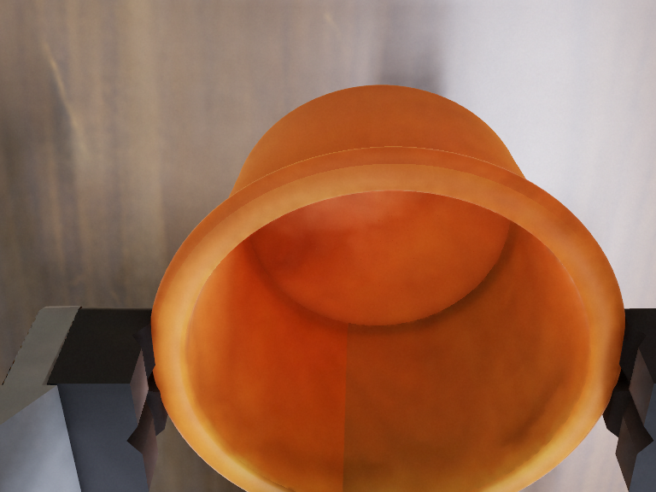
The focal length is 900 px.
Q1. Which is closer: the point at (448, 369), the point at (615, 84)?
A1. the point at (448, 369)

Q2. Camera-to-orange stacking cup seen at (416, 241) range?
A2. approximately 14.8 cm

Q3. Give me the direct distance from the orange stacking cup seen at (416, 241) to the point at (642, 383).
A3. approximately 5.1 cm

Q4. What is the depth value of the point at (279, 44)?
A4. approximately 22.6 cm

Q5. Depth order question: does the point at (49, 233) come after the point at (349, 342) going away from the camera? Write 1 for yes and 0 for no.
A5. 1

